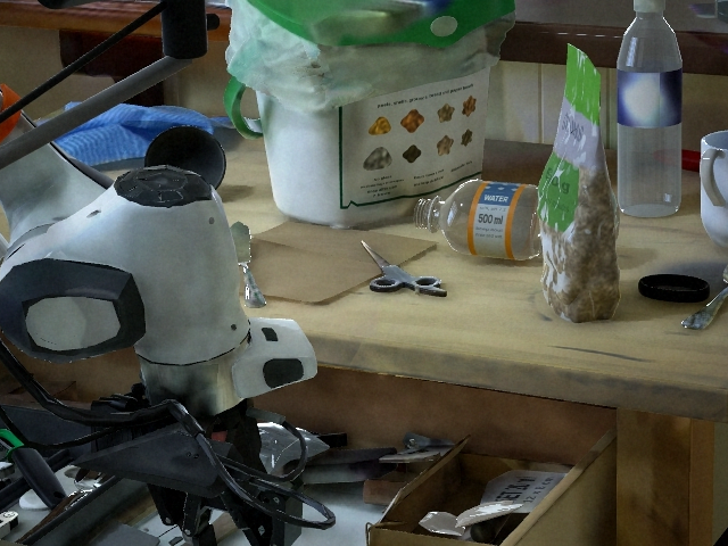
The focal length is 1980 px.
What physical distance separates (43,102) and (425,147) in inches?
32.15

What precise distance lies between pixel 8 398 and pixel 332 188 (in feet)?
1.240

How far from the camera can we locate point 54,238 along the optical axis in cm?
143.4

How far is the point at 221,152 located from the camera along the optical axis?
203.4 cm

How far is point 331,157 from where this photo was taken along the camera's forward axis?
1.884 m

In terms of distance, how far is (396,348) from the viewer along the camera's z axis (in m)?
1.602

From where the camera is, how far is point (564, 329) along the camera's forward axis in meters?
1.621

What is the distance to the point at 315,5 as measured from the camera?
1.839 m

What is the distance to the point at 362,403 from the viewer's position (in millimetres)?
1831

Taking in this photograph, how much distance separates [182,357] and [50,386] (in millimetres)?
537

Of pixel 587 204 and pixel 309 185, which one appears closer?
pixel 587 204

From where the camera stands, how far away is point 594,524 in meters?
1.628

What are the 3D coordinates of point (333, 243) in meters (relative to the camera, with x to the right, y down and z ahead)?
(-0.028, -0.027, 1.864)

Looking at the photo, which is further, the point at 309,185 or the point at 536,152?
the point at 536,152

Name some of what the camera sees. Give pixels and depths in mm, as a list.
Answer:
- brown paper [289, 247]: 1859 mm
- black band [698, 292]: 1670 mm
- plastic bottle [468, 216]: 1778 mm
- water bottle [653, 43]: 1871 mm

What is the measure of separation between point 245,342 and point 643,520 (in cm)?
35.4

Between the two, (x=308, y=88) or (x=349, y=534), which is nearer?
(x=349, y=534)

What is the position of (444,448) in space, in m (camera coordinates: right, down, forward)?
(0.072, 0.158, 1.788)
